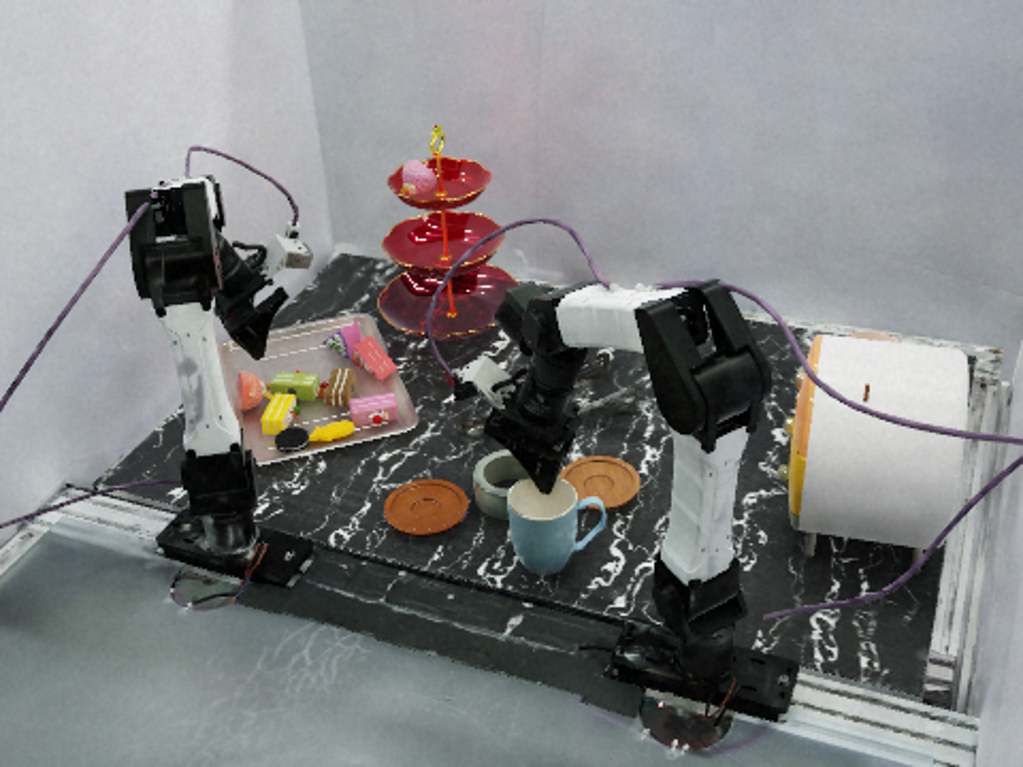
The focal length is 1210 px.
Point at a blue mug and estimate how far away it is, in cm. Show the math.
Location: (533, 537)
Edge pixels: (509, 526), (604, 526)
Span in the image = 604 − 509 = 95 px
Actual span ≈ 11.9 cm
Depth = focal length × actual span ÷ span in the image = 1210 × 11.9 ÷ 95 = 151.6 cm
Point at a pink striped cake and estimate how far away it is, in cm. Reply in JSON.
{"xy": [384, 405], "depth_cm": 175.0}
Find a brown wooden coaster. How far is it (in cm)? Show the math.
Location: (429, 503)
Edge pixels: (383, 508), (468, 508)
Span in the image = 468 − 383 = 85 px
Actual span ≈ 11.2 cm
Depth = focal length × actual span ÷ span in the image = 1210 × 11.2 ÷ 85 = 159.4 cm
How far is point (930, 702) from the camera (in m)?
1.32
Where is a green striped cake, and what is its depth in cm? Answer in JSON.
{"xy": [295, 382], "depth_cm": 180.6}
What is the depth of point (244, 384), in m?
1.77
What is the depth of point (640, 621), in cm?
138.8
